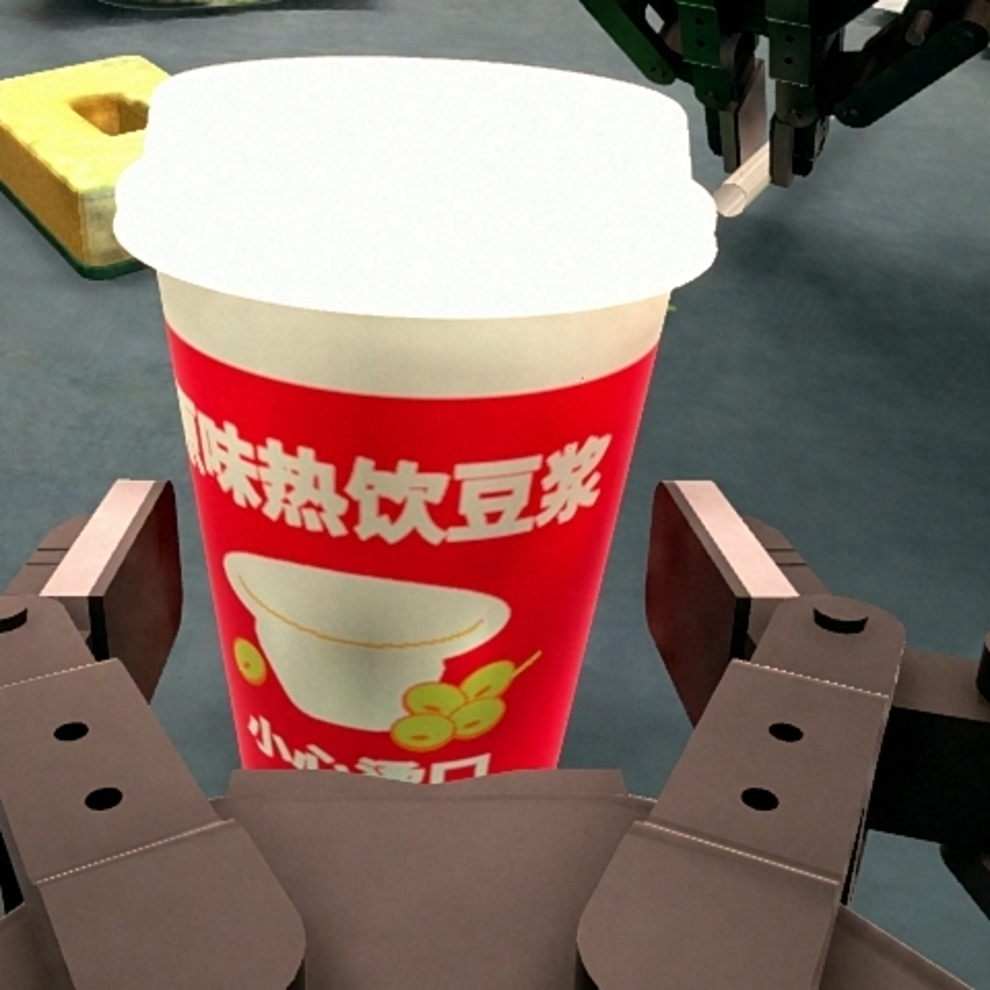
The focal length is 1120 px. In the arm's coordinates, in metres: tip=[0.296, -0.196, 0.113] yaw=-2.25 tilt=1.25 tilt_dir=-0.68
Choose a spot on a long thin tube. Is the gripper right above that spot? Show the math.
Long thin tube: at (729, 196)
Where the gripper would land: (410, 808)
Gap right in the picture ≈ 0.112 m
Gap up in the picture ≈ 0.243 m
Picture right, in the arm's axes = (cos(yaw), sin(yaw)) = (cos(-2.25), sin(-2.25)) = (-0.628, -0.778)
Picture up, in the arm's axes = (-sin(yaw), cos(yaw)) = (0.778, -0.628)
Move = gap right * picture right + gap up * picture up = 0.112 * (-0.628, -0.778) + 0.243 * (0.778, -0.628) = (0.119, -0.240) m
New position = tip + move = (0.296, -0.196) + (0.119, -0.240) = (0.415, -0.436) m
Length of the move = sqrt(0.119^2 + (-0.240)^2) = 0.268 m
Lined up (within 0.02 m)? 0.268 >= 0.02, so no
